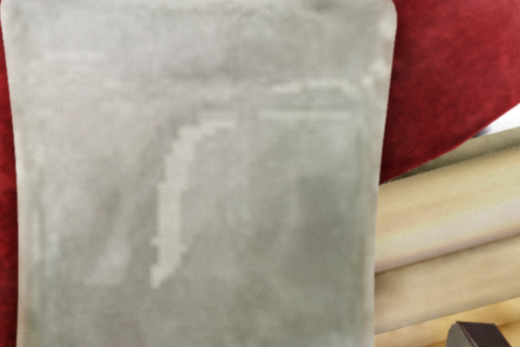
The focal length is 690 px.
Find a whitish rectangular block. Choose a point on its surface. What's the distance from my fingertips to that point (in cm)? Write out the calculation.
Where the fingertips would meet: pixel (183, 332), depth ≈ 12.4 cm
Whitish rectangular block: pixel (216, 201), depth ≈ 11.8 cm
Ahead = object depth − fingertip depth = 11.8 − 12.4 = -0.6 cm
Right of the fingertips ≈ 0.6 cm
Down from the fingertips ≈ -2.3 cm
Total distance = √(ahead² + right² + down²) = √((-0.6)² + 0.6² + (-2.3)²) = 2.5 cm
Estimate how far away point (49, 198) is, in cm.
11.8
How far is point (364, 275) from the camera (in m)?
0.123
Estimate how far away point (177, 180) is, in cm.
11.7
